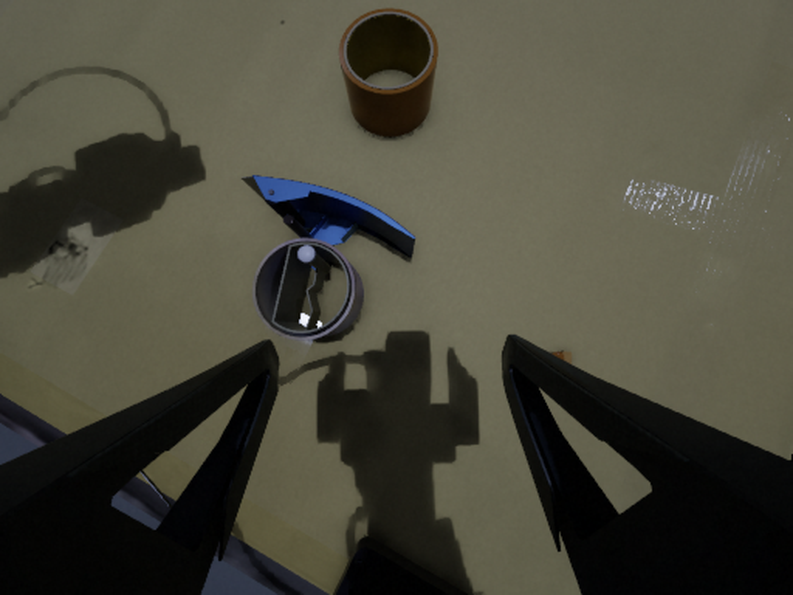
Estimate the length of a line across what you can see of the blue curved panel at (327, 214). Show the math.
Physical size ≈ 12.0 cm
Edge pixels: (266, 202), (410, 232)
Size in the image = √((410 − 266)² + (232 − 202)²) = 147 px
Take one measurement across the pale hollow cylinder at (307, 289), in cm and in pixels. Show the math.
Physical size ≈ 8.8 cm
Edge pixels: (252, 289), (363, 289)
Size in the image = 363 − 252 = 111 px
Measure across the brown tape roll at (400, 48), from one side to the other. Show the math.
Physical size ≈ 8.3 cm
Edge pixels: (342, 72), (435, 72)
Size in the image = 435 − 342 = 93 px
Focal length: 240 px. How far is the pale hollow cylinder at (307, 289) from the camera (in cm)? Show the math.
Depth = focal length × physical size ÷ size in the image = 240 × 8.8 ÷ 111 = 19.0 cm
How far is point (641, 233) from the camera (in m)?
0.240
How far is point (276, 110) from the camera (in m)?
0.263
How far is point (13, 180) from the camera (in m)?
0.257
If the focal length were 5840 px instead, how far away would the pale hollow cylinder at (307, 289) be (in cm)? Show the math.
Depth = focal length × physical size ÷ size in the image = 5840 × 8.8 ÷ 111 = 463.0 cm
